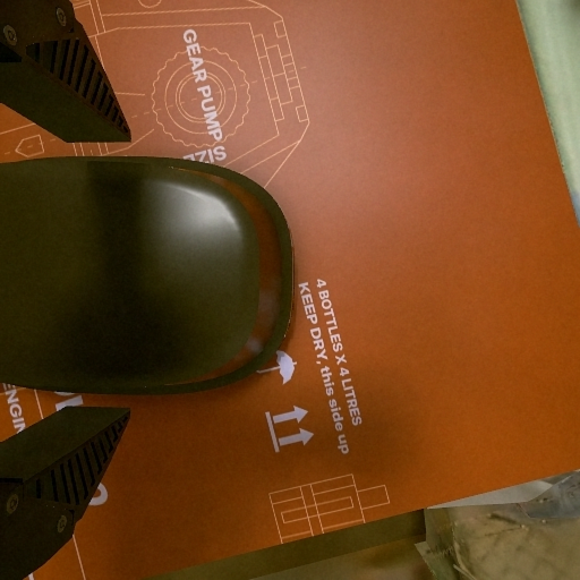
Operator: Depth estimate for the dark oval container at pixel (84, 254), please. I need it in centimeters.
Robot: 19.1
Operator: what is distance of the surface at (281, 382) to the camera
I need it in centimeters.
Robot: 24.6
Operator: How far does the surface at (168, 80) lie from the point of view of this shot (centimeters)?
Robot: 24.6
Operator: How far away from the viewer does the surface at (402, 355) sit (centimeters)?
Robot: 24.2
Operator: From the camera's viewpoint, is the surface at (182, 551) closer in than the surface at (28, 322)?
Robot: no
Operator: Compute the norm of the vector from the surface at (281, 382) to the dark oval container at pixel (84, 254). I need it in centimeters.
Robot: 12.1
Operator: Estimate the camera's range to the surface at (313, 460). I need it in centimeters.
Robot: 24.6
Operator: i need the depth for the surface at (184, 48)
I need it in centimeters.
Robot: 24.5
